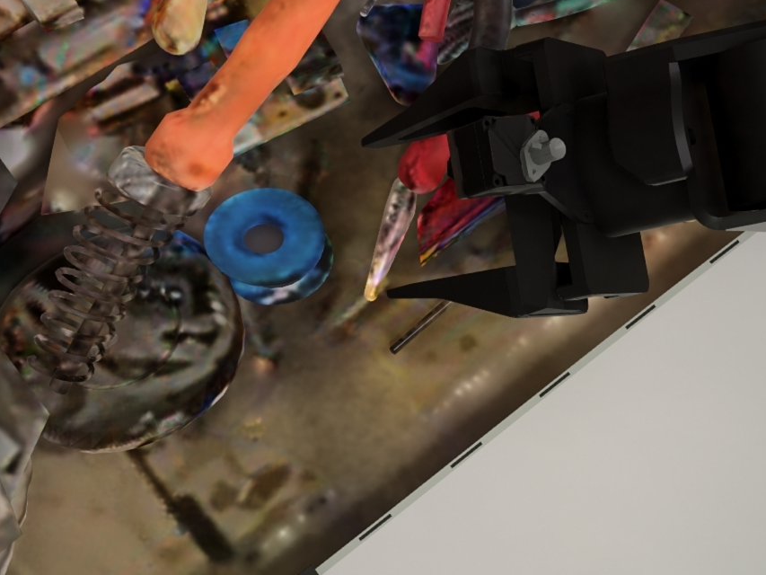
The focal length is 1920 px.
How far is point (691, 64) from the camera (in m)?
0.73
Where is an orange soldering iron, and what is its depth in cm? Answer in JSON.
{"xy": [286, 24], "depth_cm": 71.6}
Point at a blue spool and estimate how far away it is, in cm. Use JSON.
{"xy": [291, 243], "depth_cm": 83.1}
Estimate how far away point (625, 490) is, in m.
0.78
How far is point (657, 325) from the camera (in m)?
0.80
